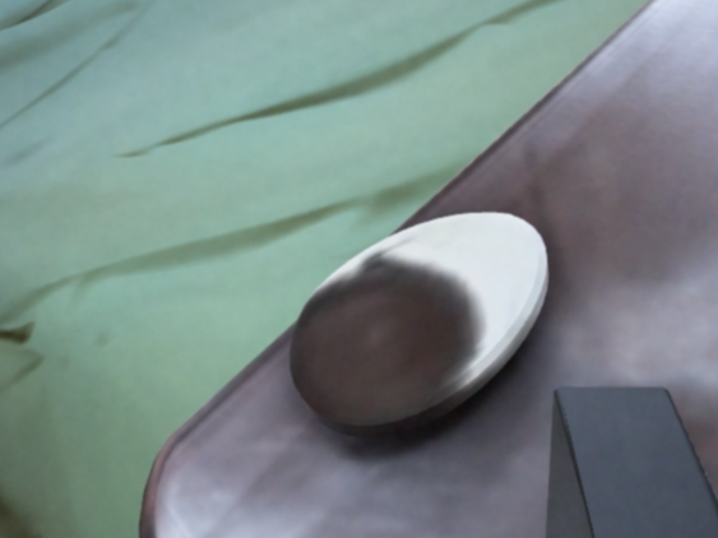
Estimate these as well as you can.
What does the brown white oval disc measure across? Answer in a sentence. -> Width-wise, the brown white oval disc comes in at 3.5 cm.
